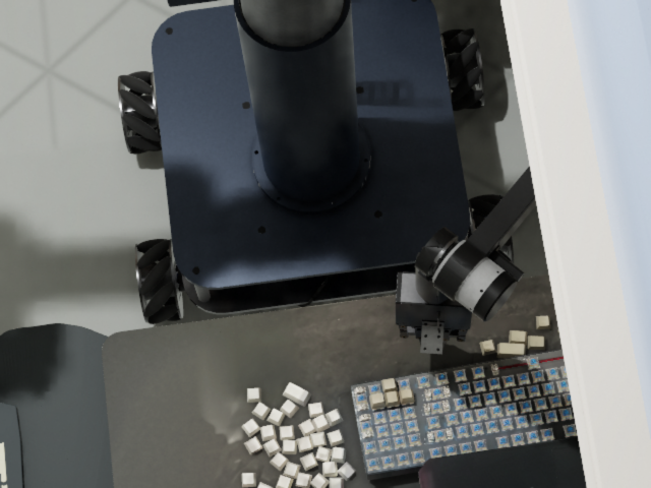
> Which has more distance from the camera: pixel <205, 309> or the keycap at pixel <302, 394>? Answer in a sentence.
Pixel <205, 309> lies farther out.
> As seen in the photo, which lies farther from the camera: pixel <336, 67> or pixel <495, 252>? Answer in a sentence.
Pixel <336, 67> is more distant.
> What distance separates pixel <238, 223> from the camera (metres)? Tell me briefly.
Maybe 3.05 m.
> For the log: distance between pixel <418, 410> and the keycap at pixel <302, 394> (metres)? Answer in a sentence.
I'd say 0.15 m.
> Looking at this photo, would you say pixel <195, 277> is nearer to the camera than pixel <418, 410>? Yes or no?
No.
